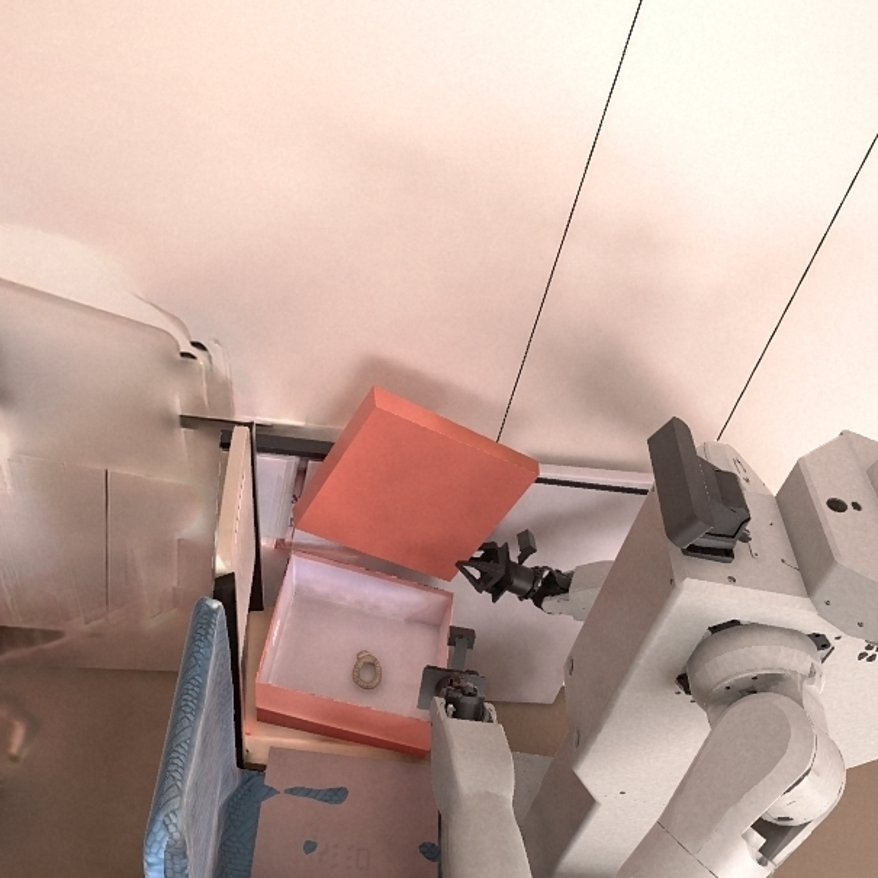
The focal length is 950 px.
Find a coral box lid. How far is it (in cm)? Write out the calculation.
Location: (411, 513)
Edges: (328, 453), (493, 530)
Size in pixels = sqrt((493 - 328)^2 + (530 - 453)^2) = 182 px
Actual size ≈ 32.9 cm
Depth = focal length * actual size / size in pixels = 950 * 32.9 / 182 = 171.7 cm
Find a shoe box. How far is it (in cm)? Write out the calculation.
Location: (347, 613)
Edges: (337, 738), (374, 570)
Size in pixels = sqrt((374 - 337)^2 + (738 - 570)^2) = 172 px
Actual size ≈ 32.4 cm
Depth = focal length * actual size / size in pixels = 950 * 32.4 / 172 = 179.0 cm
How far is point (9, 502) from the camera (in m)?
1.829
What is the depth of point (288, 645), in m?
1.825
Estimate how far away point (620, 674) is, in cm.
121.0
